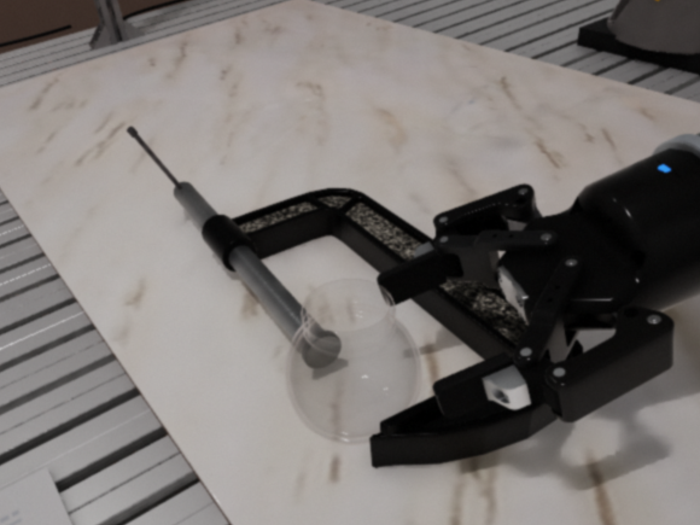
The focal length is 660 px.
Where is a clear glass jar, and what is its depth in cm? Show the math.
Position in the image: (346, 356)
Opposite edges: (310, 292), (380, 424)
Size in pixels = sqrt((380 - 310)^2 + (424 - 292)^2) = 149 px
Physical size: about 7.8 cm
Depth = focal length * physical size / size in pixels = 660 * 7.8 / 149 = 34.6 cm
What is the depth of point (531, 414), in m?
0.344
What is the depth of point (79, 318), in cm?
50.7
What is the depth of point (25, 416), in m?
0.430
